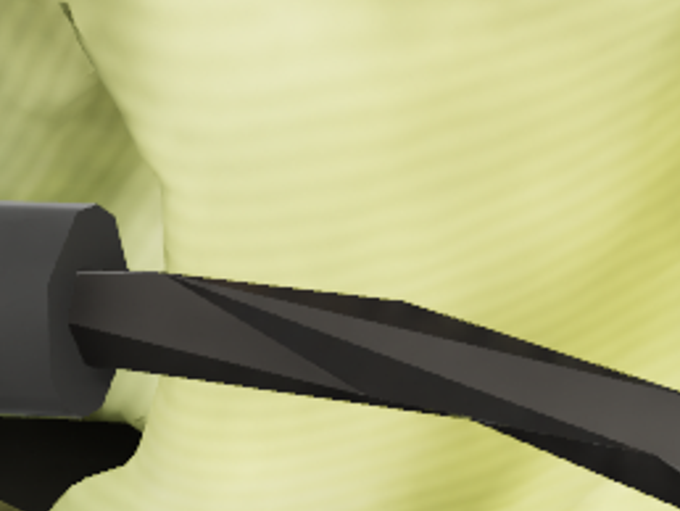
<question>What is the depth value of the spot at pixel (533, 396)?</question>
<answer>0.174m</answer>
<question>Quick check: how far is the spot at pixel (262, 151) from the spot at pixel (554, 417)?</question>
<answer>0.137m</answer>
<question>Work out how far the spot at pixel (409, 198) is from the spot at pixel (225, 180).</question>
<answer>0.015m</answer>
<question>between the spot at pixel (225, 180) and the spot at pixel (554, 417) which is further from camera</question>
<answer>the spot at pixel (225, 180)</answer>
<question>Please give distance of the spot at pixel (533, 396) from the spot at pixel (151, 185).</question>
<answer>0.170m</answer>
<question>Let me know how far beyond the spot at pixel (291, 298) the spot at pixel (409, 198) sits along the viewing direction.</question>
<answer>0.130m</answer>
